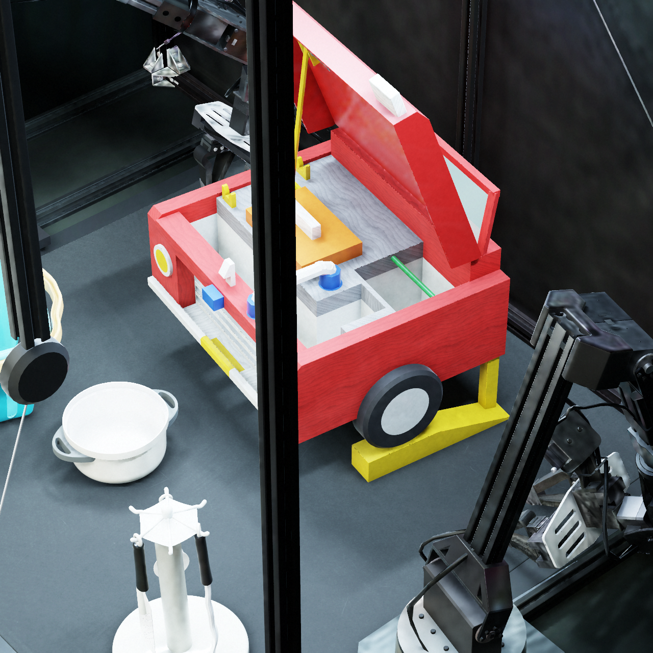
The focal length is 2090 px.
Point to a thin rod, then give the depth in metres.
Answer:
(300, 107), 2.302 metres

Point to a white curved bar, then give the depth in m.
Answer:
(331, 275), 2.238 m

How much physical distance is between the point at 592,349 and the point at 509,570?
479 millimetres

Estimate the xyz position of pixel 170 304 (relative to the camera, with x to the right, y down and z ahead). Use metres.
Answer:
(-0.178, -0.025, 2.374)

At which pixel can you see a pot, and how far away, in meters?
(124, 451), 2.326 meters

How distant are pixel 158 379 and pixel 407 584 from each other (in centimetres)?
42.3

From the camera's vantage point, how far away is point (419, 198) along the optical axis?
2290mm

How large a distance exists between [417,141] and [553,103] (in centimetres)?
25.8

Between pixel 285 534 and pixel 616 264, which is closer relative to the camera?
pixel 285 534

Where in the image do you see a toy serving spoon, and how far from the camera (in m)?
(204, 559), 1.989 m

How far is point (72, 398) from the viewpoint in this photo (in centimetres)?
239.6

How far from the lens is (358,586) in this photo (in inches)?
85.69

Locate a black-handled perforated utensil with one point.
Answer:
(144, 624)

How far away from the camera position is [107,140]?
2.78 metres

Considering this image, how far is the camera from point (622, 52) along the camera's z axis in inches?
84.37

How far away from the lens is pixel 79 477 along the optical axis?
90.55 inches

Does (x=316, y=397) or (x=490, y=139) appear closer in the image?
(x=316, y=397)

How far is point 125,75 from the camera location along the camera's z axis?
2862 millimetres

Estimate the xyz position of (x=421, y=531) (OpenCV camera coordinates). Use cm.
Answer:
(10.2, 21.9, 223.6)

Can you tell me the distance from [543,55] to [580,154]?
11.6cm

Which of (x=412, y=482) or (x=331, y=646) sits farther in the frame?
(x=412, y=482)

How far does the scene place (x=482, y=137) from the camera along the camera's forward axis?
2.40 m
